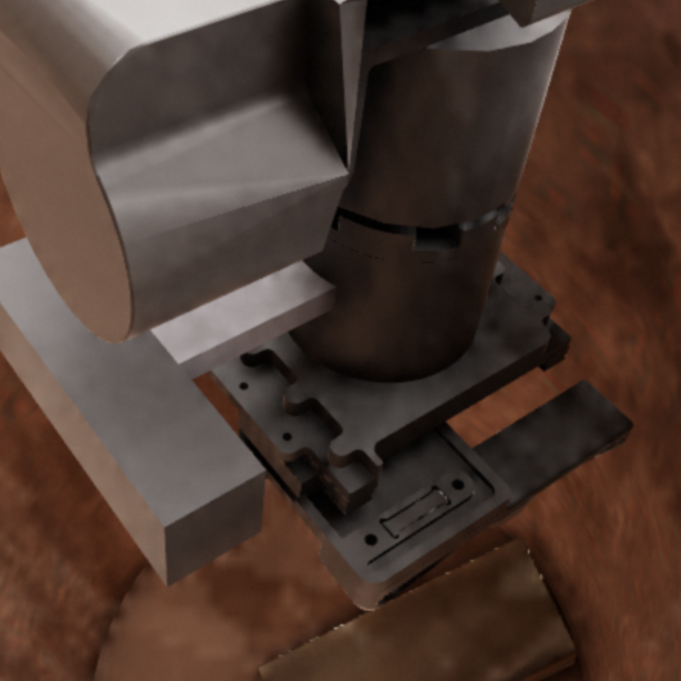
Input: how much deeper in the frame is the surface at (391, 619) than the surface at (262, 493)
I need it in centimeters. Tell me briefly.
Output: Approximately 31.5 cm.
Input: depth from camera for the grey brown block near (464, 631)
I need it in centimeters. Answer in a sentence.
Output: It's 53.4 cm away.
Input: depth of the surface at (588, 337)
I need it in centimeters. Tell me briefly.
Output: Maybe 37.8 cm.
Input: Where along the depth axis is the surface at (208, 3), counting from the camera (centimeters)? Tell me briefly.
Output: 17.5 cm.
Input: What's the as-the-crow-flies distance from the grey brown block near (464, 631) to the surface at (391, 619) (centimeters)? Tell me briefly.
Output: ~3.8 cm
Input: How much farther into the scene does the surface at (641, 557) lie than the surface at (511, 98) (centimeters)? Tell me briefly.
Output: Just about 18.0 cm.
Input: Give me the range from the camera to the surface at (51, 28). I need it in centimeters. Tell me briefly.
Output: Estimated at 17.3 cm.
Input: what's the real distance the surface at (208, 3) to the surface at (511, 98)
I need it in centimeters. Tell me briefly.
Output: About 7.4 cm, straight-line.
